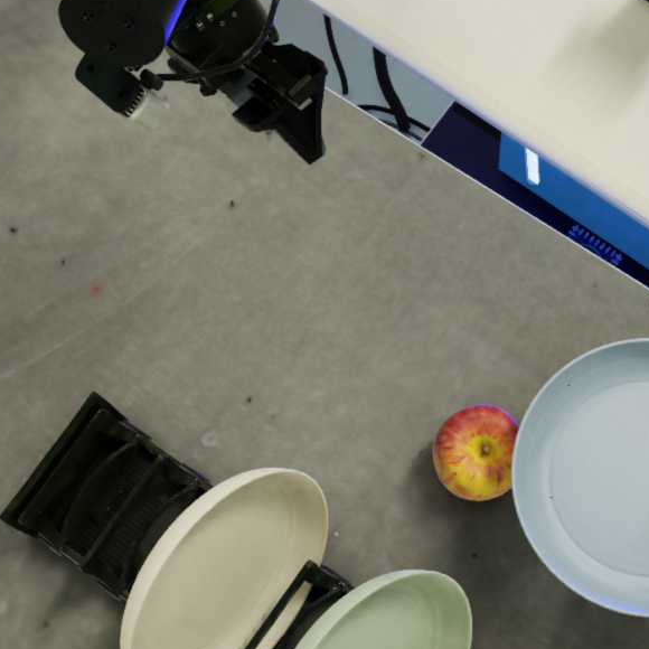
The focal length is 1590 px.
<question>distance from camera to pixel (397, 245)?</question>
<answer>Maybe 1281 millimetres.</answer>
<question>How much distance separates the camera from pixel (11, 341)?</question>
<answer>That's 1289 millimetres.</answer>
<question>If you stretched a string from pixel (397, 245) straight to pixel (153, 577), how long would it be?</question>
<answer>roughly 376 millimetres</answer>
